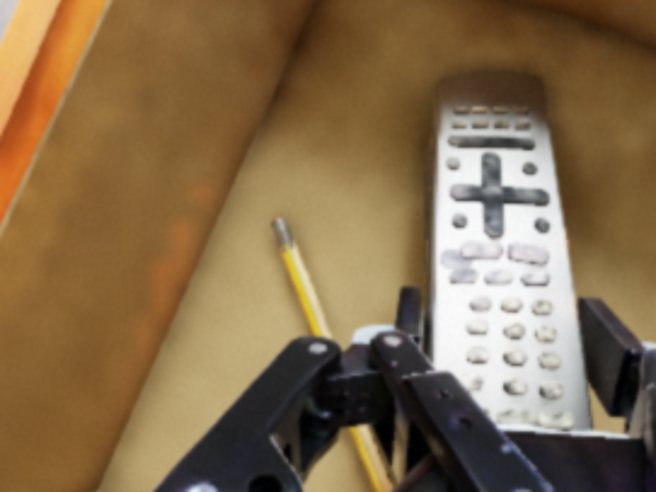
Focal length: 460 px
Prompt: What vertical offset, in the gripper frame, lies between the yellow pencil @ [284, 243] and the gripper's approach axis (inches)?
Response: 0.2 in up in the tool frame.

Prompt: How much more forward travel do the fingers need to be level with the yellow pencil @ [284, 243] (inches)?
Response: Estimated 2.4 in.

Prompt: Give me the side offset to the yellow pencil @ [284, 243], measured from the fingertips. Report lengths in inches.
Response: Looks like 3.6 in left.

